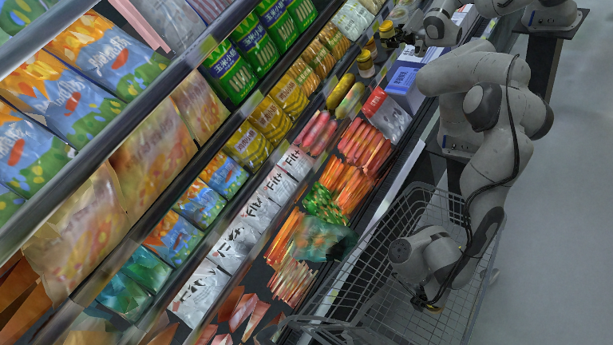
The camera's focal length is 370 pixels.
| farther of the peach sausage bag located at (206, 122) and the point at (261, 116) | the point at (261, 116) |
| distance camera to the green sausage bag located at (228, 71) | 1.04 meters |
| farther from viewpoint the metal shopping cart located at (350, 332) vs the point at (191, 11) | the metal shopping cart located at (350, 332) |
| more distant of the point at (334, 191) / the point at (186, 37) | the point at (334, 191) |
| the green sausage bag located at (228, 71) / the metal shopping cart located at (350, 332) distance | 0.84 meters |
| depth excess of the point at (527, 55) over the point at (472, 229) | 0.86 meters |
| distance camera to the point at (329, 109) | 1.56 meters |
